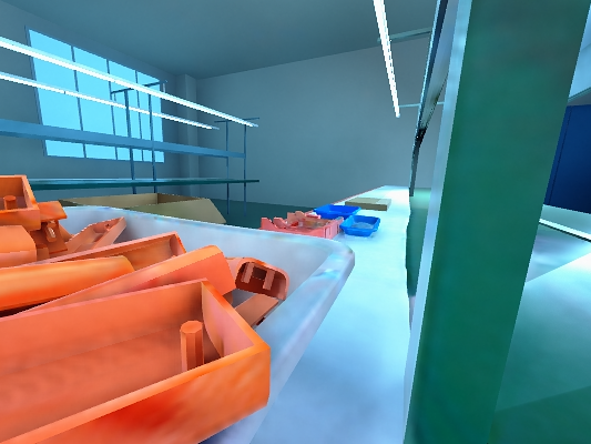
What's the camera depth reading for the point at column 435, row 392?

4.8 inches.

Let me know the depth of the point at column 566, row 7.

Roughly 3.4 inches.

Depth to the point at column 336, row 292, please.

4.6 inches, roughly.

Now find how far the point at column 530, row 185 is from the point at column 566, row 7.

About 2.2 inches.

